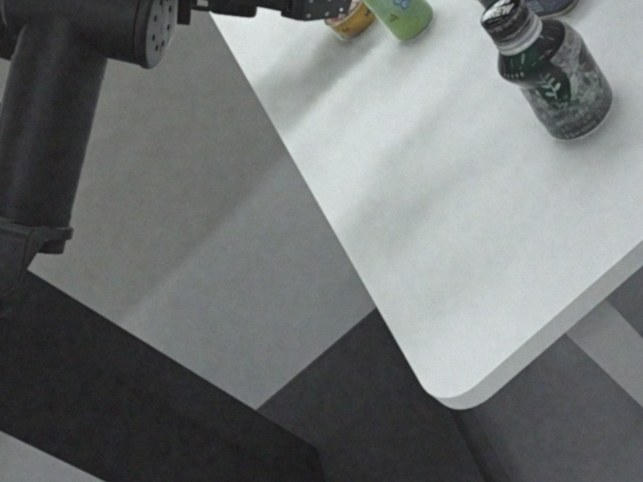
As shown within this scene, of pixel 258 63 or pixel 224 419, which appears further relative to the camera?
pixel 224 419

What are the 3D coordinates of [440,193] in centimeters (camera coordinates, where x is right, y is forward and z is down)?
(11.4, 78.3, -4.5)

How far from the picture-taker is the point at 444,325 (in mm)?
683

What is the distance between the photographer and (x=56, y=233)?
2.205 ft

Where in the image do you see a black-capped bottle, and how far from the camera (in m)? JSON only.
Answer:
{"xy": [549, 71], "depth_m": 0.645}

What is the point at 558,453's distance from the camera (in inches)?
57.54

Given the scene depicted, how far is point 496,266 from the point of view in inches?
26.79

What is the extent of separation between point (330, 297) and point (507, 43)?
156.3 centimetres

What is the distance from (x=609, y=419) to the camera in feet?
4.69

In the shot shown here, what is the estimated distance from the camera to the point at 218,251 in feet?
8.96

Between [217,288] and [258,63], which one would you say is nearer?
[258,63]

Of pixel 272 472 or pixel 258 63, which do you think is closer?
pixel 258 63

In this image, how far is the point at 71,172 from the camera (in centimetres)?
67.8

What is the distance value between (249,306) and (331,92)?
1.44 metres

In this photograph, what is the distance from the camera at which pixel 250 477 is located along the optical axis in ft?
4.51

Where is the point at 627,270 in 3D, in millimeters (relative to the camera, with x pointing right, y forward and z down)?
(226, 608, 22)

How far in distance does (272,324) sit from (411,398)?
0.85 m

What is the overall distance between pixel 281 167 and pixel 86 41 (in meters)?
2.10
